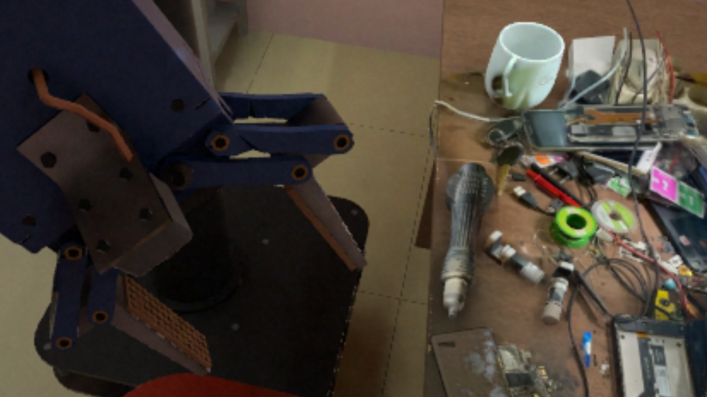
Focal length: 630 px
Give me the width of the mug, please. [cm] Roughly is fine. Answer in JSON.
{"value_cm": 9}
which is deeper the small circuit board @ (x=531, y=379) or the mug
Answer in JSON.
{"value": "mug"}
Determine the distance from the open phone @ (x=623, y=120) to the mug @ (x=526, y=53). [cm] Roughly is fine. Answer in JSON.
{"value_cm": 17}
